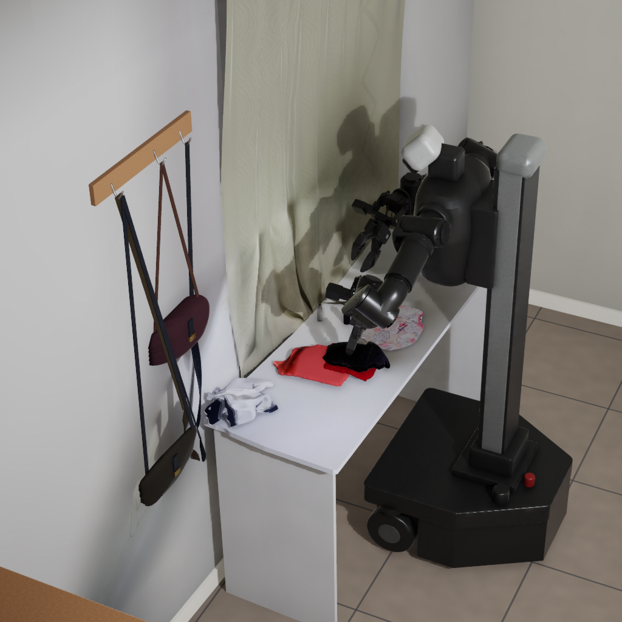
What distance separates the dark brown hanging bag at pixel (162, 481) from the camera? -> 13.3 ft
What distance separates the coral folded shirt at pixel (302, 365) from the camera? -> 14.7 ft
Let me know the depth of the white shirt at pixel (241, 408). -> 14.2 ft
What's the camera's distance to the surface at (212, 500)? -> 15.1 ft
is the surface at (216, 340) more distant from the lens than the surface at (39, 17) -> yes
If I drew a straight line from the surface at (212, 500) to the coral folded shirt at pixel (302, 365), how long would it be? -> 1.8 ft
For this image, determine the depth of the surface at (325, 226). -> 15.6 ft
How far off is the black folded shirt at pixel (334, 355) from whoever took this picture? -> 14.7 ft
